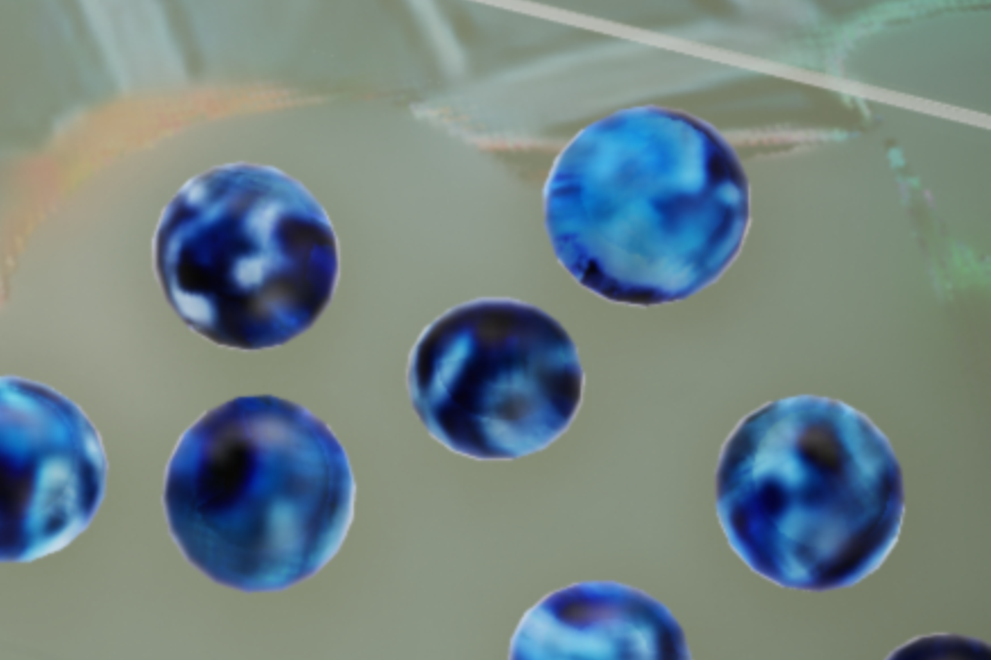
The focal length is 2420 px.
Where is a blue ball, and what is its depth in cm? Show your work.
Position in the image: (230, 252)
Edges: (183, 186), (310, 328)
Apparent span = √((310 − 183)² + (328 − 186)²) = 191 px
True span ≈ 2.8 cm
Distance = focal length × true span ÷ apparent span = 2420 × 2.8 ÷ 191 = 35.5 cm
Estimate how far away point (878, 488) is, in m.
0.342
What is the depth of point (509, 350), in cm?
34.5
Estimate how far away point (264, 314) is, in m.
0.350
